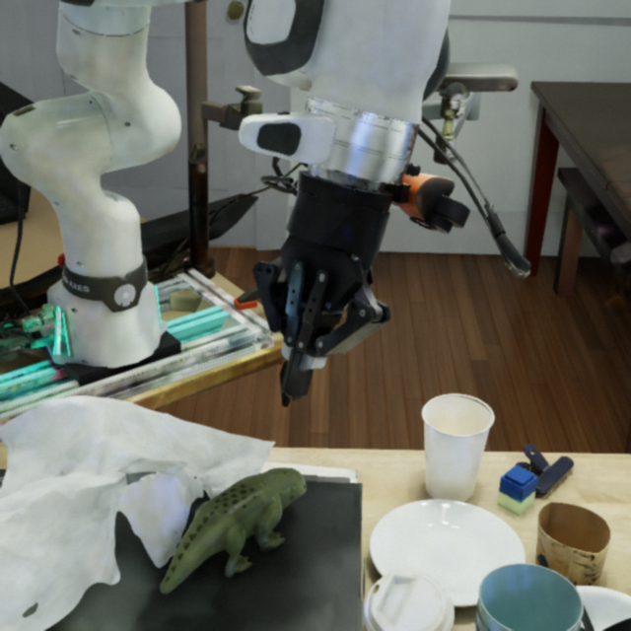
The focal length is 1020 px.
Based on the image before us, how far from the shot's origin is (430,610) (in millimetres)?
1037

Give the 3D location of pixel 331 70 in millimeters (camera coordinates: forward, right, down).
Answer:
(735, 12, -177)

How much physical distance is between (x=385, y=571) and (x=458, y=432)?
0.229 m

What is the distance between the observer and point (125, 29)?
1219 millimetres

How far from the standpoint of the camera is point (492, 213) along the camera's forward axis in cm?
80.7

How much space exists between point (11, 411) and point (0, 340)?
0.668 ft

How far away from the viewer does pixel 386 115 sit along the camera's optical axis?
72.6 centimetres

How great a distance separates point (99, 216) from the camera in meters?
1.386

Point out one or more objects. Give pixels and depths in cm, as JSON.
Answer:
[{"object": "white paper cup", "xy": [448, 467], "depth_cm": 120.0}, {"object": "dark clip", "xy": [547, 483], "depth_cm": 124.7}, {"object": "green reptile toy", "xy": [217, 533], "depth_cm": 80.1}]

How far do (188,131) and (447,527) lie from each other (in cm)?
85.3

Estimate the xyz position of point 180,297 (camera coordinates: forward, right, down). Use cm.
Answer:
(172.6, -22.9, -3.1)

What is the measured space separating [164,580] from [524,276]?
1.266ft

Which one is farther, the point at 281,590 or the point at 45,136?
the point at 45,136

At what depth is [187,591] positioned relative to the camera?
809 millimetres

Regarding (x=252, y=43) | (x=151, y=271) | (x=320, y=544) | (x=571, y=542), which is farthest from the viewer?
(x=151, y=271)

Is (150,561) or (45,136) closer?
(150,561)

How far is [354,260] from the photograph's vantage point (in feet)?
2.503

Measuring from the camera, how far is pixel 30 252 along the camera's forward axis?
193.5 cm
